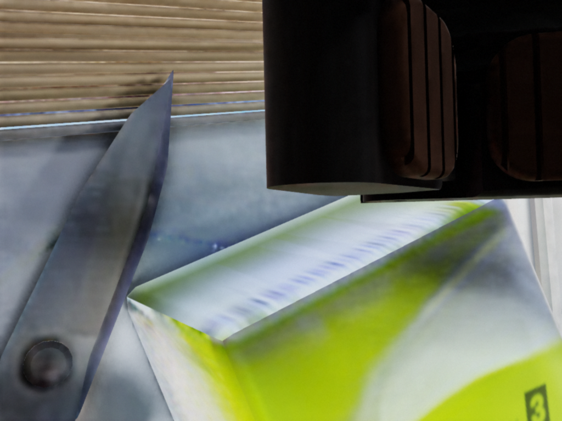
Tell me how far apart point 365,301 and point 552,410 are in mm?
67

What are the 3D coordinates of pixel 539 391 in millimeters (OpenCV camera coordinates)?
(69, 49, 135)

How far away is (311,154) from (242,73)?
0.131 meters

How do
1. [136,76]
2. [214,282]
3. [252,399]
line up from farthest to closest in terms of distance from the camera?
[136,76]
[214,282]
[252,399]

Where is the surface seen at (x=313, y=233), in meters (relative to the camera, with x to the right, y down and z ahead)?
(0.009, 0.007, 0.147)

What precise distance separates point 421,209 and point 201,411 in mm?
80

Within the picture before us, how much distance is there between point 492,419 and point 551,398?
0.023 m

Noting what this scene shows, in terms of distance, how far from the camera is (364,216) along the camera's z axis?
150 mm

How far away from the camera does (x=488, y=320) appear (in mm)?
131

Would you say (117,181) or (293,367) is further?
(117,181)

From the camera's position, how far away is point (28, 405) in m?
0.121

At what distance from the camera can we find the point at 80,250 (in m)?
0.132

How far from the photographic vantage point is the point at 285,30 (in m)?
0.045

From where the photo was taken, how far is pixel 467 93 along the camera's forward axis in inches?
2.54

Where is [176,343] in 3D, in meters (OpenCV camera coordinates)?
(-0.025, 0.031, 0.118)

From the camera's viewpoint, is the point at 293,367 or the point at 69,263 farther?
the point at 69,263

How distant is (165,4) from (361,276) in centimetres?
10.5

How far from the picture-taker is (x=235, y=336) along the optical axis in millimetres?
102

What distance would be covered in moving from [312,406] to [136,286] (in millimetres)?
62

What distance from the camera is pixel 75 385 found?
0.126m

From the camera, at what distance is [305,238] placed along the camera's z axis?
14.4 cm

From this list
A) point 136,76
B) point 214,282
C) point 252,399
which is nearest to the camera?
point 252,399

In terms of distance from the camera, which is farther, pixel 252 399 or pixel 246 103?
pixel 246 103
